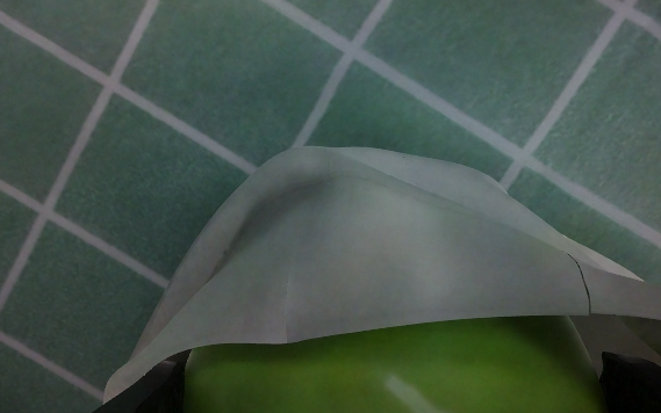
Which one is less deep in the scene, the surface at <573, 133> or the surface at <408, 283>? surface at <408, 283>
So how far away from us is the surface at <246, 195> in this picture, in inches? 5.9
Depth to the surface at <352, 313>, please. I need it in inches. 4.4
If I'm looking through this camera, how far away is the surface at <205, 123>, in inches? 7.9
